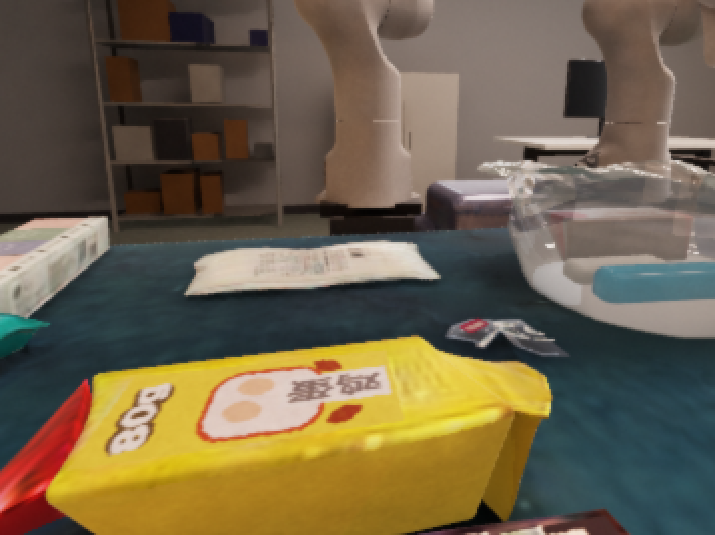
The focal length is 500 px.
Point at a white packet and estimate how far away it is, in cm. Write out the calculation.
Position in the image: (229, 267)
Edge pixels: (198, 272), (422, 260)
Size in the image = √((422 − 198)² + (272 − 260)²) = 224 px
True size ≈ 23.5 cm
Depth = focal length × true size ÷ size in the image = 500 × 23.5 ÷ 224 = 52.5 cm
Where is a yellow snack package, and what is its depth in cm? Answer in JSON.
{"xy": [367, 471], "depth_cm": 16.6}
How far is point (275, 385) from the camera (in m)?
0.189
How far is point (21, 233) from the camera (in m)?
0.522
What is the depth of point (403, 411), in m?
0.173
